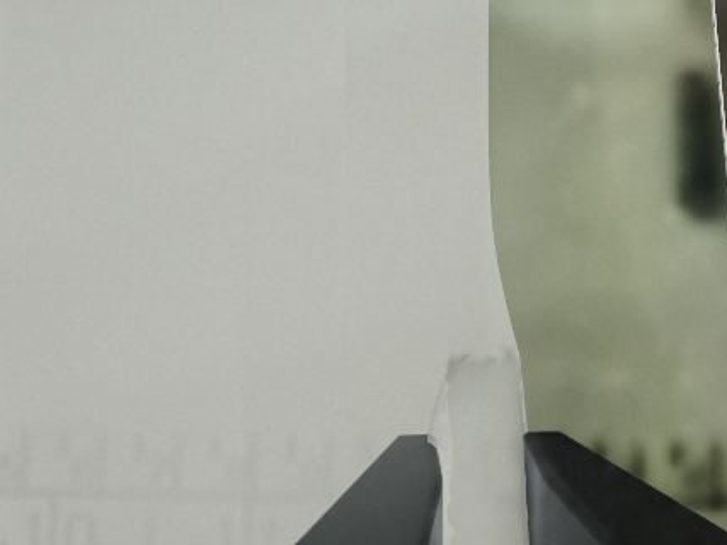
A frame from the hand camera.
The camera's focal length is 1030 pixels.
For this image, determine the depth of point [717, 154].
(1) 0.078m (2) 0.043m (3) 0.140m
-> (3) 0.140m
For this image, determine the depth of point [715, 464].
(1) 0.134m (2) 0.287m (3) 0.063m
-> (1) 0.134m
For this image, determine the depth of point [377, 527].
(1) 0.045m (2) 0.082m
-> (2) 0.082m
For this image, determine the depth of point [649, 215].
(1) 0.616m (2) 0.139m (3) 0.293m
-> (2) 0.139m
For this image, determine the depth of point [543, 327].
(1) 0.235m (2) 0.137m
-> (2) 0.137m
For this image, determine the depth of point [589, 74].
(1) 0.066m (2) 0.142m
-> (2) 0.142m
